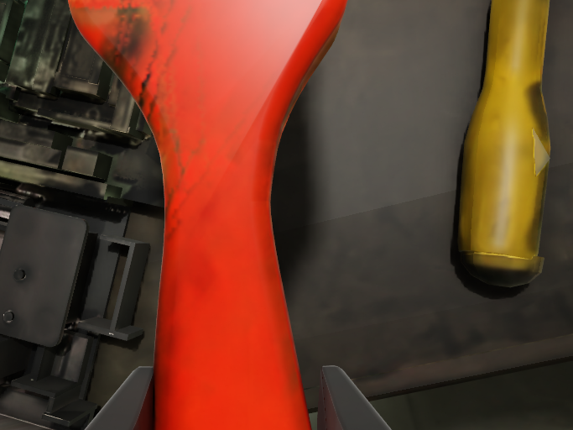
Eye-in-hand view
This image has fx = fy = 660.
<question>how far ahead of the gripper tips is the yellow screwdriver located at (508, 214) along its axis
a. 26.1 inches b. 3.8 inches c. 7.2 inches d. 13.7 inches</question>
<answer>b. 3.8 inches</answer>
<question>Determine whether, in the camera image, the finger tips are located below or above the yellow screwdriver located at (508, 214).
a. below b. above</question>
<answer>a. below</answer>
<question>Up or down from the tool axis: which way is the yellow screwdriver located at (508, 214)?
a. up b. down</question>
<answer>b. down</answer>
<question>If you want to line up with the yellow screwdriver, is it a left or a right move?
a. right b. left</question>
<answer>a. right</answer>
